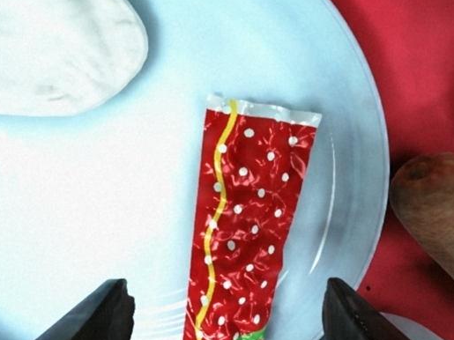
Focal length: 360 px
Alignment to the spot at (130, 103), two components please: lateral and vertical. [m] left by 0.04m / up by 0.03m
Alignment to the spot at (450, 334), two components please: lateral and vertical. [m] right by 0.11m / down by 0.08m
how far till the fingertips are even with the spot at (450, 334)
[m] approx. 0.06m
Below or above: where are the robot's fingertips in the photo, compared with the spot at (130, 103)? below
